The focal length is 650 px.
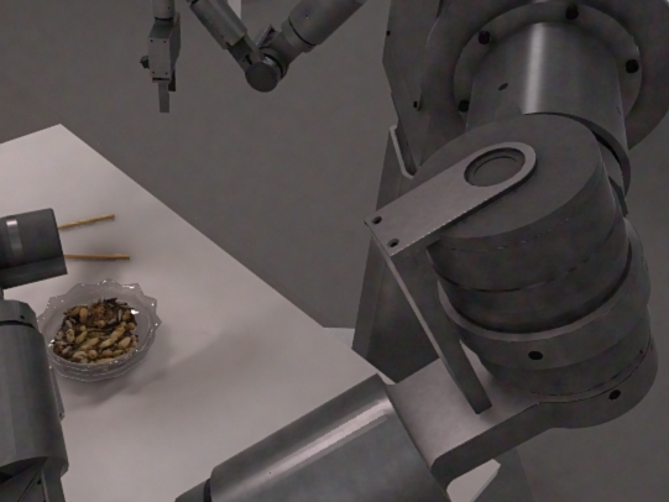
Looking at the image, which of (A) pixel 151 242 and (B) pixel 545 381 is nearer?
(B) pixel 545 381

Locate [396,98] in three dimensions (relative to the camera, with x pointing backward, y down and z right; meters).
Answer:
(-0.892, -0.211, 0.085)

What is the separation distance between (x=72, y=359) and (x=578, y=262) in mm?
785

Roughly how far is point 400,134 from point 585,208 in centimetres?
62.2

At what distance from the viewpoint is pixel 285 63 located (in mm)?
1431

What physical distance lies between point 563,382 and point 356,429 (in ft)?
0.426

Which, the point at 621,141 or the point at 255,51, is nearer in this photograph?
the point at 621,141

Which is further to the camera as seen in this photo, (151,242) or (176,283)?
(151,242)

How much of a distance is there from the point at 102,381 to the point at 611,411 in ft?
2.423

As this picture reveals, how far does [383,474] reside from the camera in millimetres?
414

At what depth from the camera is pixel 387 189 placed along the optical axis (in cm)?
97.2

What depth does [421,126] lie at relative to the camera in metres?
0.752

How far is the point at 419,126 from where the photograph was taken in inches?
29.81

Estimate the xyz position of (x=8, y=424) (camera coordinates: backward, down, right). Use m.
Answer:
(-0.454, 0.125, -0.234)

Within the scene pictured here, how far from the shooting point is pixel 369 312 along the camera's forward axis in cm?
109.8

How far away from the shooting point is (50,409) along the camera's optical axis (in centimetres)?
48.3

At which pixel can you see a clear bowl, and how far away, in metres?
(61, 304), 1.001 metres

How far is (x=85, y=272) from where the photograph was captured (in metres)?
1.112
